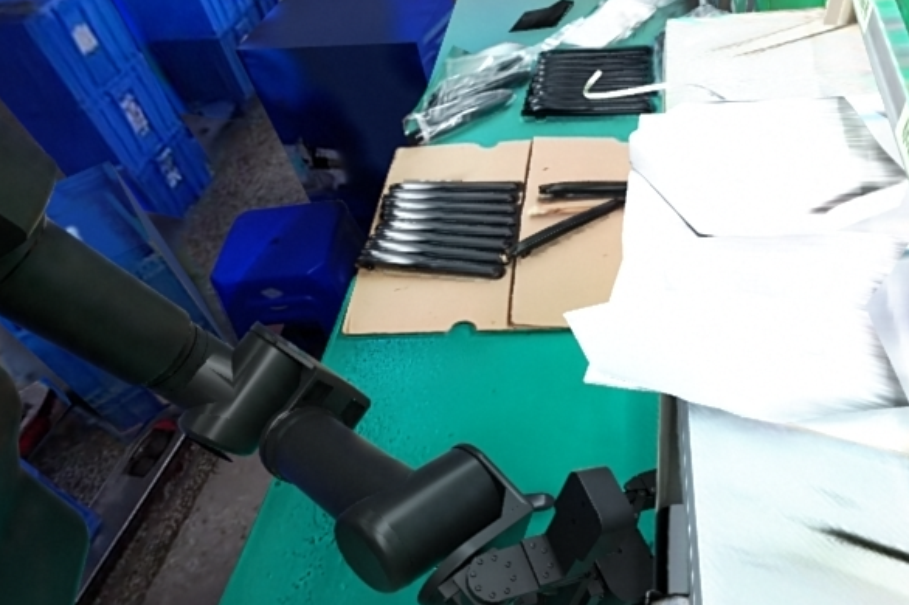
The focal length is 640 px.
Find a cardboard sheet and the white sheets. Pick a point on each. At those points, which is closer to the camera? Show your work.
Cardboard sheet: pixel (402, 303), depth: about 97.7 cm
White sheets: pixel (782, 356), depth: about 37.2 cm
Compare the depths: 37.2 < 97.7
Closer to the camera: white sheets
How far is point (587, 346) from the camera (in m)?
0.399
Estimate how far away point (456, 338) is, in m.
0.926
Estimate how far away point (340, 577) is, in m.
0.726
